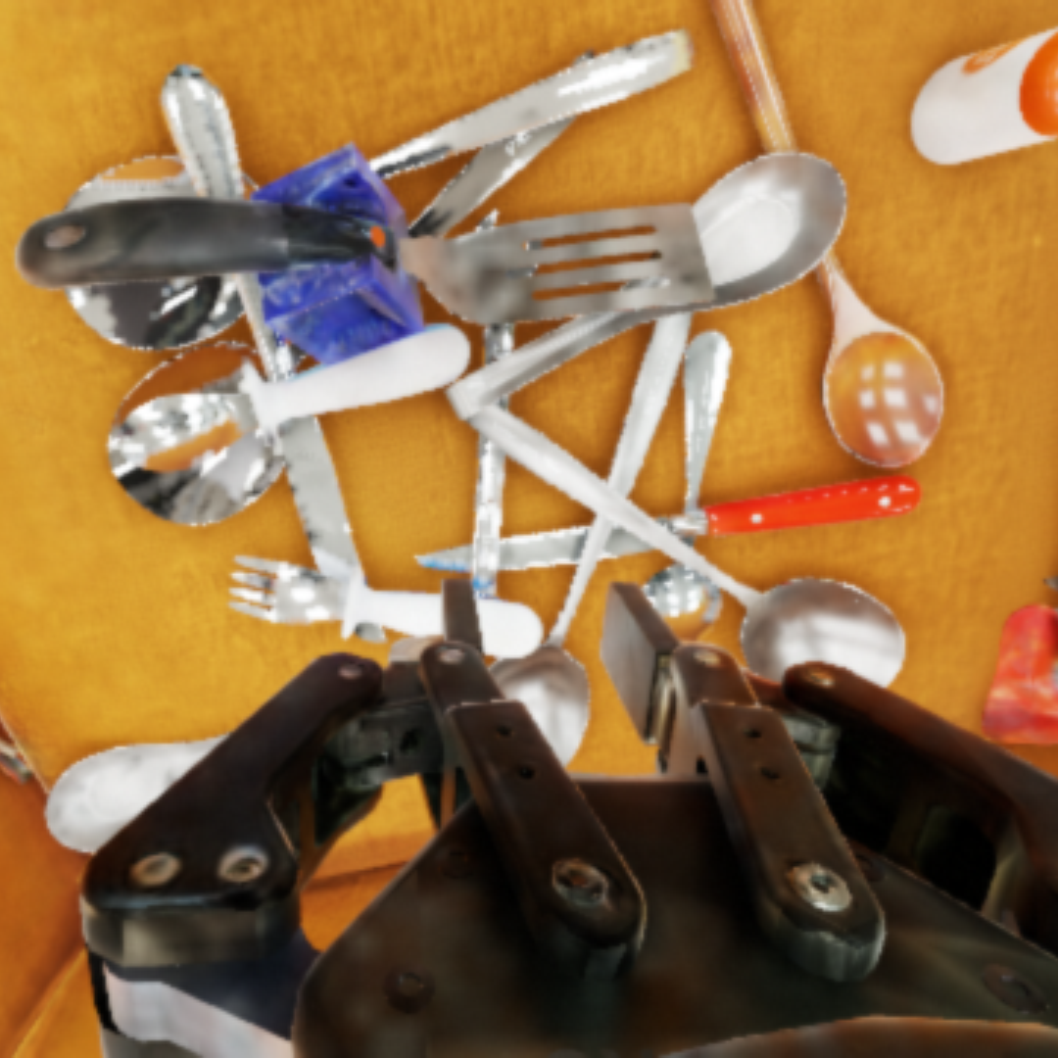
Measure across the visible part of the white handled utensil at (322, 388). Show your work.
True span ≈ 13.2 cm
Edges: (117, 443), (469, 349)
Span in the image = √((469 - 117)² + (443 - 349)²) = 364 px
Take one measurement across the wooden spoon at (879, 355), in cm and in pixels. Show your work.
True span ≈ 4.0 cm
Edges: (823, 358), (928, 354)
Span in the image = √((928 - 823)² + (358 - 354)²) = 105 px
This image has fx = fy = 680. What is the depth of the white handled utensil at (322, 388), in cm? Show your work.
Depth = focal length × true span / span in the image = 680 × 13.2 / 364 = 24.7 cm
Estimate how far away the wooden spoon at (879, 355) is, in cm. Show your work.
Depth = focal length × true span / span in the image = 680 × 4.0 / 105 = 25.9 cm
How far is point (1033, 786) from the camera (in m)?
0.094
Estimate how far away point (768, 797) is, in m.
0.084
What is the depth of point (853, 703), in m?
0.113
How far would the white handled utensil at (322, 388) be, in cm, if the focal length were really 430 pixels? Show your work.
Depth = focal length × true span / span in the image = 430 × 13.2 / 364 = 15.6 cm
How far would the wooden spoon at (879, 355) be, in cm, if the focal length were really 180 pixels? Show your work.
Depth = focal length × true span / span in the image = 180 × 4.0 / 105 = 6.9 cm
